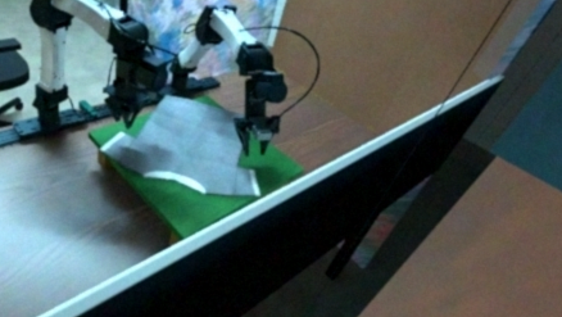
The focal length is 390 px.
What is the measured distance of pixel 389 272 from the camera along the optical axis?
214.9 centimetres

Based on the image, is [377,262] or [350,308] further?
[377,262]

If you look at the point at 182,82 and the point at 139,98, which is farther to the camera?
the point at 182,82

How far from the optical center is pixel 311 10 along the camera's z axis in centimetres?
166.6

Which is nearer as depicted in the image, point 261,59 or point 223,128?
point 261,59

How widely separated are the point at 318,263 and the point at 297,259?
1172 mm

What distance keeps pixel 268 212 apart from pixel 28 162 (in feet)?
2.583

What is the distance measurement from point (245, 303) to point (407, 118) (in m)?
1.013

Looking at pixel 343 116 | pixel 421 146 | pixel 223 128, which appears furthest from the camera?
pixel 343 116

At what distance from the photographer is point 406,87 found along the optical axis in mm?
1537

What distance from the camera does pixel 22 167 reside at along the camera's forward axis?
96.9cm

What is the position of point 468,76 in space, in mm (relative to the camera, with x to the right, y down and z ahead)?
(581, -266, 1398)

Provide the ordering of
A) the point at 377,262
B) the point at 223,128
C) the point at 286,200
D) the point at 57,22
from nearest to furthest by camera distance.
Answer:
the point at 286,200 → the point at 57,22 → the point at 223,128 → the point at 377,262

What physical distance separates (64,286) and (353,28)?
133.5cm

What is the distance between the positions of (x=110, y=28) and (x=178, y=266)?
0.578 m

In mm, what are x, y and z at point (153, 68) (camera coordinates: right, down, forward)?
(-286, -200, 831)

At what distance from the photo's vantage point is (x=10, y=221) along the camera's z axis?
0.840 meters

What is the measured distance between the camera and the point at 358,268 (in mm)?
2101

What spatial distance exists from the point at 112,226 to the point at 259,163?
43.7 centimetres

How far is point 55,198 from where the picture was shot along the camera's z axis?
93.2 centimetres

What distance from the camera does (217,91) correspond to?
157.6cm

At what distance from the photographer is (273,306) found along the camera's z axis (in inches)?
69.81

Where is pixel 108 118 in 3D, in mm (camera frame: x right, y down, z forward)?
(-585, -133, 1238)
